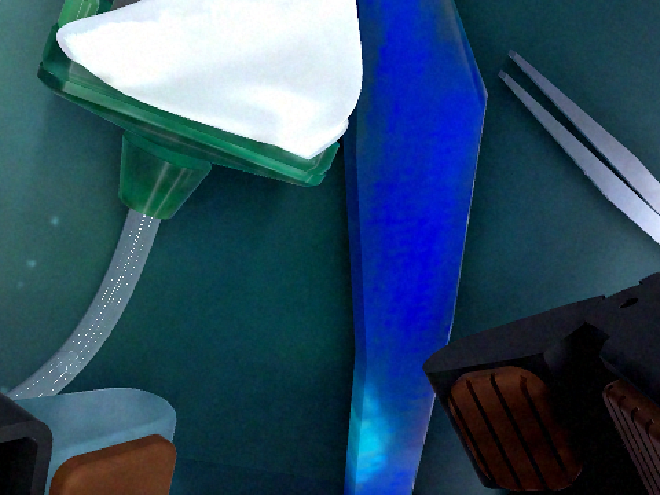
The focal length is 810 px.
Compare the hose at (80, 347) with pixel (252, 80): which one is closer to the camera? pixel (252, 80)
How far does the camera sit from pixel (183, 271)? 15.6 cm
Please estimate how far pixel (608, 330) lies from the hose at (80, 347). 8.6 cm
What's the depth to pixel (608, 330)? 9.6 cm
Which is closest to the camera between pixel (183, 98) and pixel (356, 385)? pixel (183, 98)
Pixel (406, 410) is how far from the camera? 17.3 cm
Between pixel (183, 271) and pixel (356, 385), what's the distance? 4.5 cm
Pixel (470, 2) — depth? 14.4 cm
